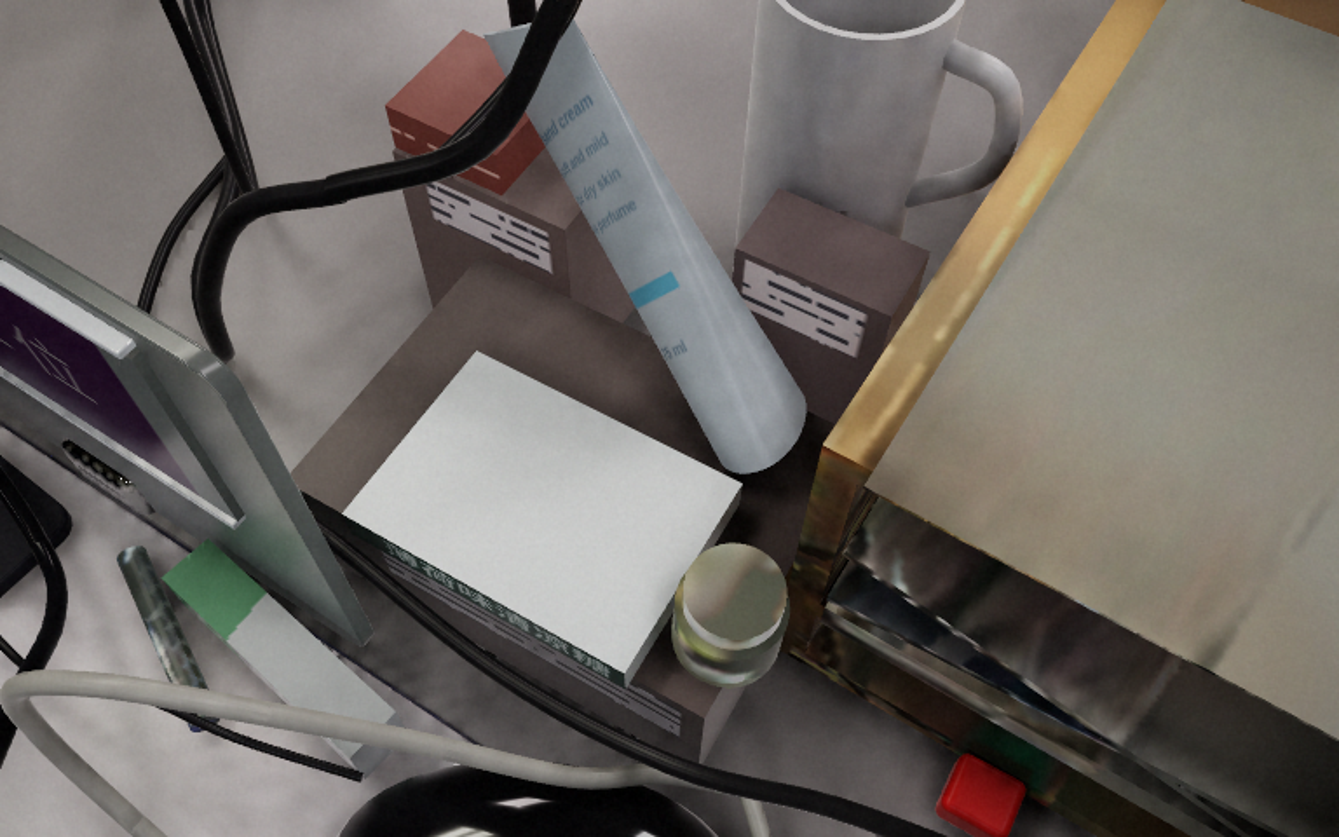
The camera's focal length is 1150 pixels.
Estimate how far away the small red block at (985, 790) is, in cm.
35.0
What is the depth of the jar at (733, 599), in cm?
33.5
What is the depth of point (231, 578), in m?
0.377
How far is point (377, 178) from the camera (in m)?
0.315
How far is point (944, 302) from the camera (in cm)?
30.3
